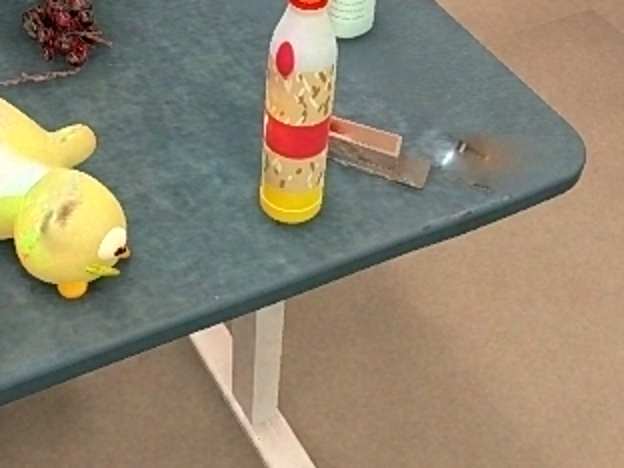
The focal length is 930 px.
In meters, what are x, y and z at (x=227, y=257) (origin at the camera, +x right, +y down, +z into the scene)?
(-0.074, 0.020, 0.824)

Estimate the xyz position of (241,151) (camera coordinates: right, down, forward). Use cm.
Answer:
(-6.9, -8.1, 91.7)

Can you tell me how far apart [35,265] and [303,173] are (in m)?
0.23

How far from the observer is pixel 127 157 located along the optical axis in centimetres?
90.0

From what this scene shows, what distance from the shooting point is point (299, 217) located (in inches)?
33.28

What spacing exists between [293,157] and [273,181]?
4.0 cm

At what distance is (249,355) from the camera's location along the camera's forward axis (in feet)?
4.97

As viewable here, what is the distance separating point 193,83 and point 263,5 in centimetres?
16.7

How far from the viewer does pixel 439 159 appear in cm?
93.0

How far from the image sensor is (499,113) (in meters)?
0.99

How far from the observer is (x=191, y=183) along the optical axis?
2.896ft

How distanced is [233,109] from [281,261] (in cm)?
21.0

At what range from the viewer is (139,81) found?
3.210 feet

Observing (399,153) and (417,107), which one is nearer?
(399,153)

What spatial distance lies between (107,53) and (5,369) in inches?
15.86

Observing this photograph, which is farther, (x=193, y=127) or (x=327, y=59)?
(x=193, y=127)

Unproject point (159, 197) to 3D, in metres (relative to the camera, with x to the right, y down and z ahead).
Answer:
(-0.140, -0.034, 0.867)

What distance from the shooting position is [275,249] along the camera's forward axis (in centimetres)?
83.4

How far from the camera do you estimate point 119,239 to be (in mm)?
764

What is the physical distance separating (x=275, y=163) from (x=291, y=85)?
0.294ft

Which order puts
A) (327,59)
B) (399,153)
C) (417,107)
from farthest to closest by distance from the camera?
1. (417,107)
2. (399,153)
3. (327,59)

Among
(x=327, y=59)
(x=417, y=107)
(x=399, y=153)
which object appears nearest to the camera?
(x=327, y=59)
